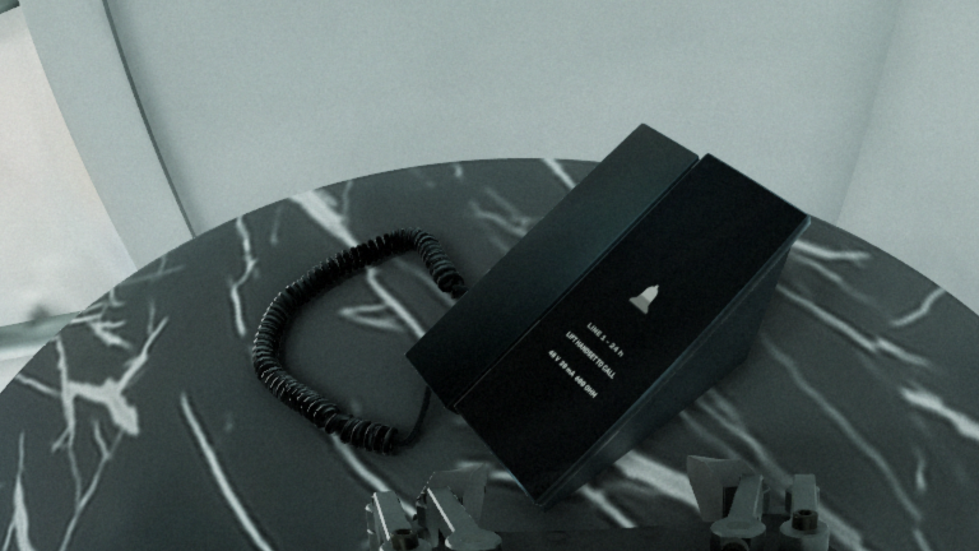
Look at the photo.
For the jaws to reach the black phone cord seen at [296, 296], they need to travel 0.181 m to the left, 0.059 m up and 0.166 m forward.
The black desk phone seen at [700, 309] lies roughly 0.105 m from the fingertips.
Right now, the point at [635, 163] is 0.183 m from the gripper tips.
